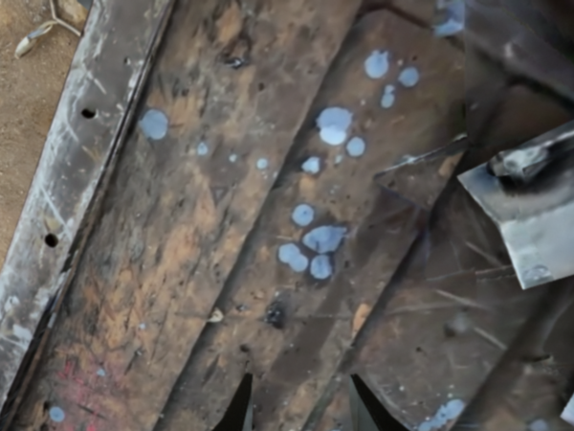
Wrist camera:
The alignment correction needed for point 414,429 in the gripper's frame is 2.7 inches to the right and 2.0 inches down.
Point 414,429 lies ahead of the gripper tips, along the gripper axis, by 2.4 inches.
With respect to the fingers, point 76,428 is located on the left.
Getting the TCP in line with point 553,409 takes 5.9 inches to the right and 1.5 inches down.
